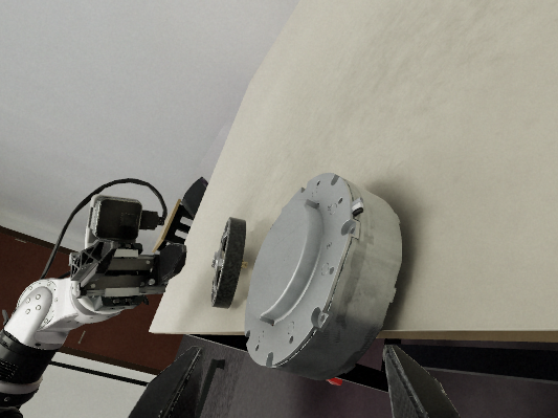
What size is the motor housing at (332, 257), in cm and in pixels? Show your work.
Actual span: about 8.2 cm
Edges: (286, 371), (362, 187)
Span in pixels = sqrt((362 - 286)^2 + (371 - 187)^2) = 199 px
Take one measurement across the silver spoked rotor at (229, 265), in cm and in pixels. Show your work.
Actual span: about 8.1 cm
Edges: (221, 307), (238, 219)
Span in pixels = sqrt((238 - 221)^2 + (307 - 219)^2) = 90 px
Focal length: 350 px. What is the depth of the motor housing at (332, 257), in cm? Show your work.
Distance = focal length * actual span / span in pixels = 350 * 8.2 / 199 = 14.4 cm
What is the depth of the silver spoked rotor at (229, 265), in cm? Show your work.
Distance = focal length * actual span / span in pixels = 350 * 8.1 / 90 = 31.5 cm
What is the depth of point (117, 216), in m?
0.362
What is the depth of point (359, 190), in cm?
15.6
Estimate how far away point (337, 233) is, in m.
0.139
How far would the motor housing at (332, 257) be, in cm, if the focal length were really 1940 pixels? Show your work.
Distance = focal length * actual span / span in pixels = 1940 * 8.2 / 199 = 79.9 cm
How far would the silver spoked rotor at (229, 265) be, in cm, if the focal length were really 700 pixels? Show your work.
Distance = focal length * actual span / span in pixels = 700 * 8.1 / 90 = 63.0 cm
